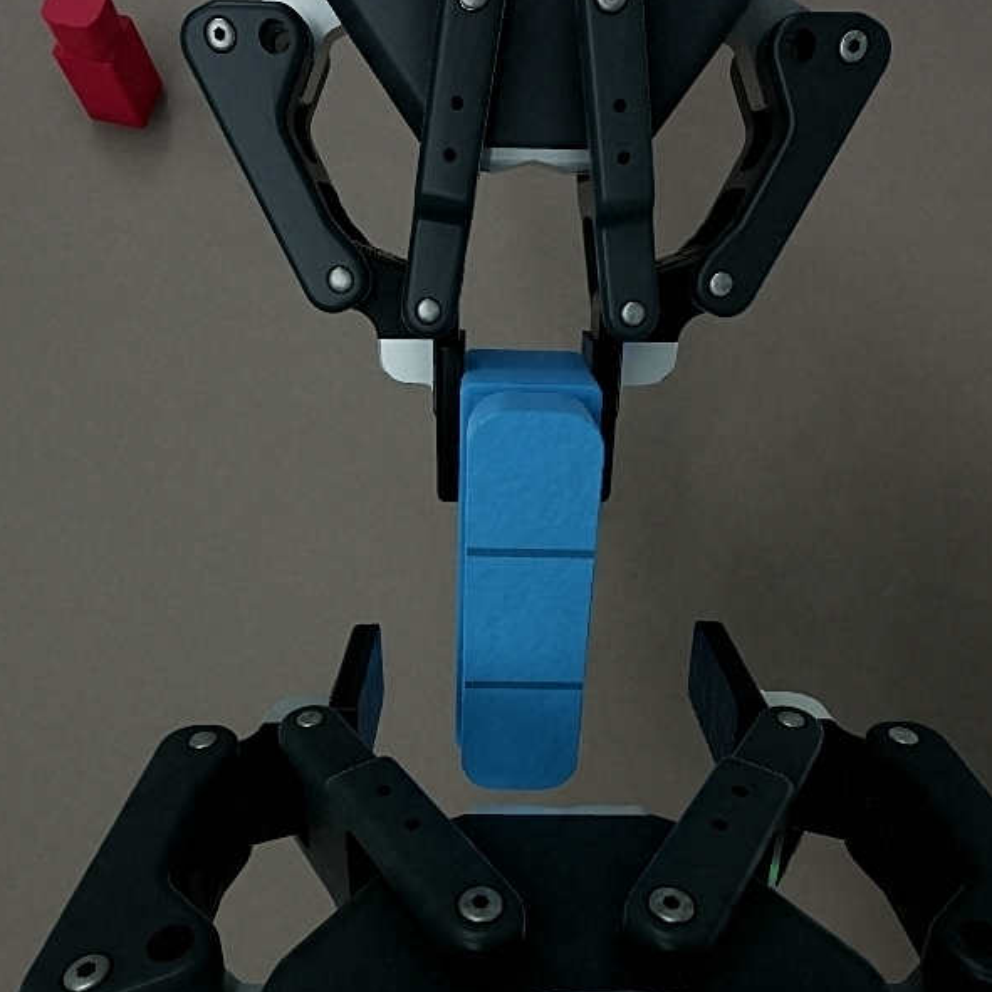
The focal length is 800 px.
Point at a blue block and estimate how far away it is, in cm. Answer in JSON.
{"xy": [544, 457], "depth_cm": 15.4}
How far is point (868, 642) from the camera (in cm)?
34.1
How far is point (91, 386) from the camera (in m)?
0.37
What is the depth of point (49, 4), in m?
0.36
